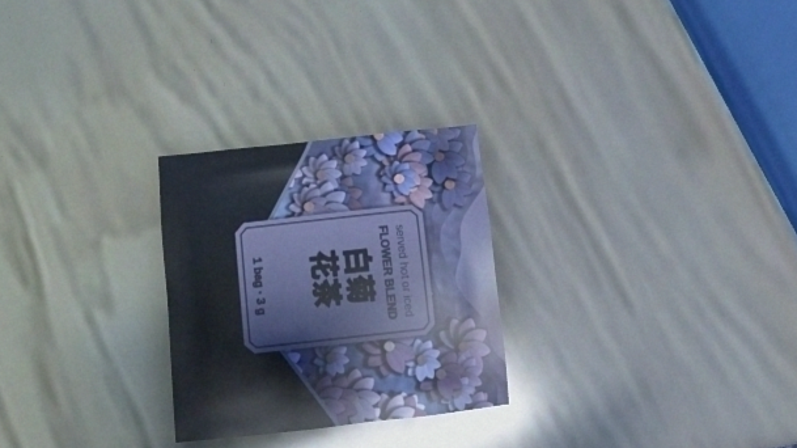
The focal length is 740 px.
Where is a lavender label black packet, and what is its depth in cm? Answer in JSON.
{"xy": [390, 246], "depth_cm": 20.0}
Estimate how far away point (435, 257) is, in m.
0.20
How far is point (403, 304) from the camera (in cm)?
19.8
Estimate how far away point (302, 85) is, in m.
0.21
